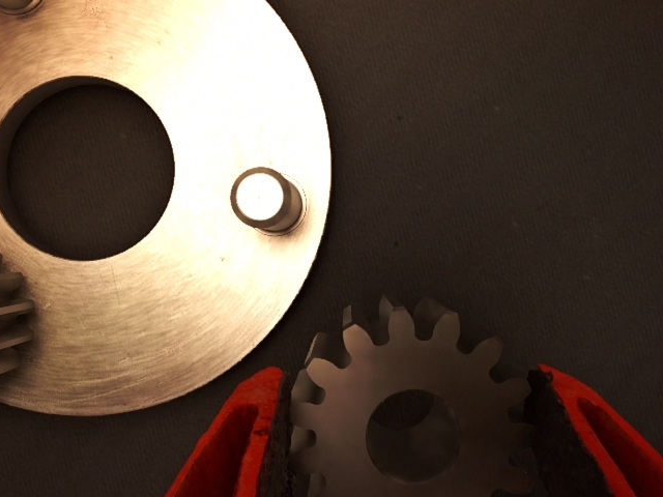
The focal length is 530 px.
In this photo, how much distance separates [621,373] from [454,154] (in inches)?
3.21

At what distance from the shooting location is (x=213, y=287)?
149mm

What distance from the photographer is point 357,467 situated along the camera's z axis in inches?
3.38

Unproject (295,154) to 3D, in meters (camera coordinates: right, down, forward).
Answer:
(-0.010, -0.026, 0.148)

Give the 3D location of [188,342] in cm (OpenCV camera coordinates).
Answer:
(-4.0, 2.6, 15.0)

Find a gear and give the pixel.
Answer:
(466,422)

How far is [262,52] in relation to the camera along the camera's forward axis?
14.8cm

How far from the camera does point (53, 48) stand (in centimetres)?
14.9

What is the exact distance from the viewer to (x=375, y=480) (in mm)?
86

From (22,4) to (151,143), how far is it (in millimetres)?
48

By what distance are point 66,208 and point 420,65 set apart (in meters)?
0.111

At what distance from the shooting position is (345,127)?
155mm

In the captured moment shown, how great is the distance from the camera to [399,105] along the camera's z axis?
0.155 m

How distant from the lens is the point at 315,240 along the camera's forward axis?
14.8 cm

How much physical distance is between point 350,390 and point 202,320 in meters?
0.074
